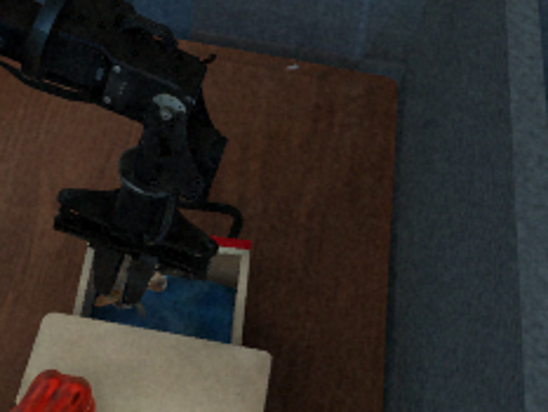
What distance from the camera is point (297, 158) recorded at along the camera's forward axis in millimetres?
868

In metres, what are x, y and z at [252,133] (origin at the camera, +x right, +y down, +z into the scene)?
(-0.019, -0.066, 0.881)

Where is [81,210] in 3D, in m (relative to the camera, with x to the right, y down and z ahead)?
(-0.118, 0.003, 0.596)

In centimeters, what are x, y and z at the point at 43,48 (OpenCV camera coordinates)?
(-11.9, -8.1, 50.4)

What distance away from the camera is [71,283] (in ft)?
2.51

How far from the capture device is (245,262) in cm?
69.2

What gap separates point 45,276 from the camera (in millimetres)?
766

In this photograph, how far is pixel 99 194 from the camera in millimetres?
610

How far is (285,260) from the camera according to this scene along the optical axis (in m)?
0.80

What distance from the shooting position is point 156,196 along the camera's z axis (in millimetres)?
562

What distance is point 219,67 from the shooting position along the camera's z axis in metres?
0.93

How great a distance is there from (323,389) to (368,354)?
49mm

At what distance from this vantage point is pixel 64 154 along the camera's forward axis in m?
0.84
